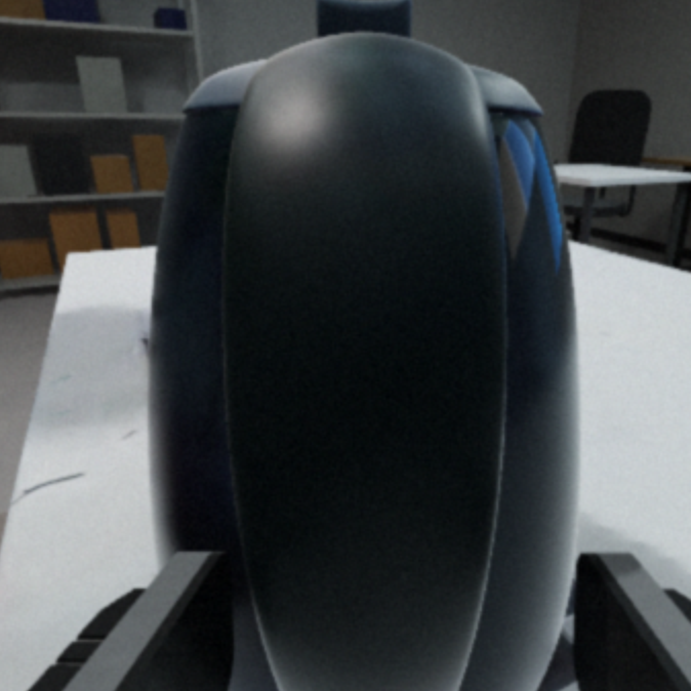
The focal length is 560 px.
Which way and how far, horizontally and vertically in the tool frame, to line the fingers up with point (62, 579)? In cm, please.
Left 15 cm, down 9 cm.
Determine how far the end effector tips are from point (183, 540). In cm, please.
10 cm.
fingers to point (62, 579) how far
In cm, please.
24 cm.
